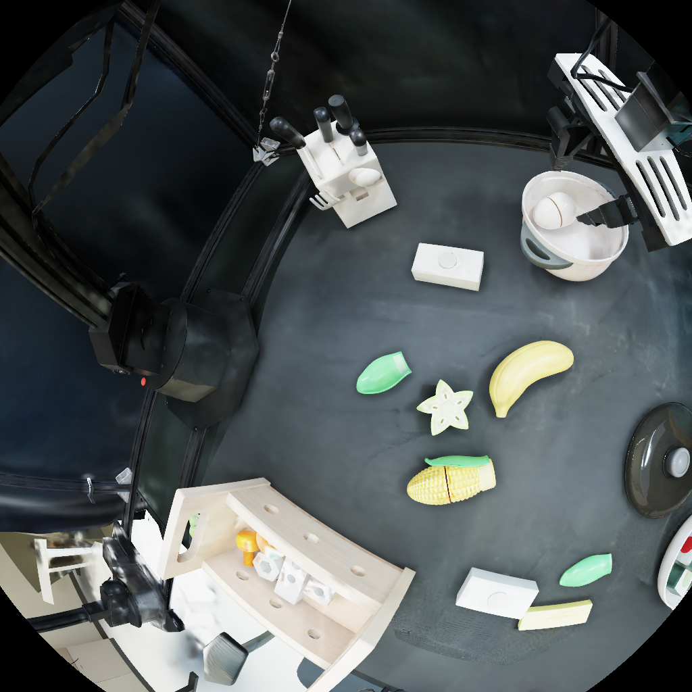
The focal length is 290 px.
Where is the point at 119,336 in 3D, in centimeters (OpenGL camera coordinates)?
(-23.9, 1.0, -24.2)

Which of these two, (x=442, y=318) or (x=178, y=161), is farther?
(x=178, y=161)

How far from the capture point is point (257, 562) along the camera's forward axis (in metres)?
0.258

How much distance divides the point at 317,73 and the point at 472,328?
0.426 metres

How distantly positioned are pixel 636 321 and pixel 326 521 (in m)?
0.391

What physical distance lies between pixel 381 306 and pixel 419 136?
0.287 metres

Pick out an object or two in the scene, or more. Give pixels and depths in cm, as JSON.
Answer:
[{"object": "toy boiled egg", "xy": [566, 205], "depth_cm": 21.4}, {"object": "black round toy pot lid", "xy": [656, 449], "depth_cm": 14.1}, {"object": "wooden container", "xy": [237, 509], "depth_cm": 23.7}, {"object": "yellow toy corn", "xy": [461, 479], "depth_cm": 20.3}]

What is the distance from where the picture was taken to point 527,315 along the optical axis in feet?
0.808

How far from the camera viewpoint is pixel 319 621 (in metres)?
0.212

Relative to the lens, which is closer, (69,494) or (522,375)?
(522,375)

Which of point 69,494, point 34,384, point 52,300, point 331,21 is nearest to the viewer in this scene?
point 331,21

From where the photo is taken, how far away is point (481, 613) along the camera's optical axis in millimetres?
177

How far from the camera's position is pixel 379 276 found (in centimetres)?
32.6

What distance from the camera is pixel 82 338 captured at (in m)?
0.341

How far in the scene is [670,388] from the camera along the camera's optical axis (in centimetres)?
15.7

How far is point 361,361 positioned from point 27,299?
542 millimetres

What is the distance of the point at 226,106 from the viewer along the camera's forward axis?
37.0cm

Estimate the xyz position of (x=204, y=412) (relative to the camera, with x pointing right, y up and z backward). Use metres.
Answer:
(-0.192, -0.090, -0.354)
